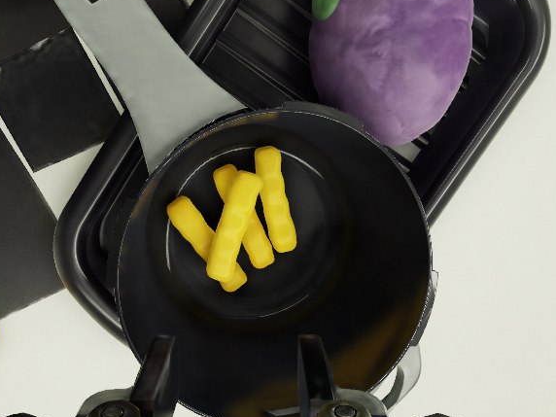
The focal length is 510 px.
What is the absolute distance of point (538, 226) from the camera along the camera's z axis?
0.995ft

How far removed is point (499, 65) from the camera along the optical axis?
25.7 cm

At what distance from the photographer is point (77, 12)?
0.16m

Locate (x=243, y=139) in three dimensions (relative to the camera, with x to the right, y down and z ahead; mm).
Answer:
(-17, -34, 249)

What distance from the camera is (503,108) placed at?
0.25 m

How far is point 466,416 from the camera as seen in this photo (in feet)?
1.06

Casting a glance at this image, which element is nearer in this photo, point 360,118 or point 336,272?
point 360,118

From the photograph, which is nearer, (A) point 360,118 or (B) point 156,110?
(B) point 156,110

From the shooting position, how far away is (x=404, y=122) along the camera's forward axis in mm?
208

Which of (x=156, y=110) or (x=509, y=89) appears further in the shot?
(x=509, y=89)

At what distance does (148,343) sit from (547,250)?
24.1 cm

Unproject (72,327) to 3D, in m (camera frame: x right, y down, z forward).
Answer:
(-0.106, 0.061, 0.259)

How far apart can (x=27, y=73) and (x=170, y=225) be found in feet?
0.32

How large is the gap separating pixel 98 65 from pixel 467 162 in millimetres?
180

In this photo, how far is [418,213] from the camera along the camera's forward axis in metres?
0.19

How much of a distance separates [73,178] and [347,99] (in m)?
0.14

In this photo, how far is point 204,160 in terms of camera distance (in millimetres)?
248
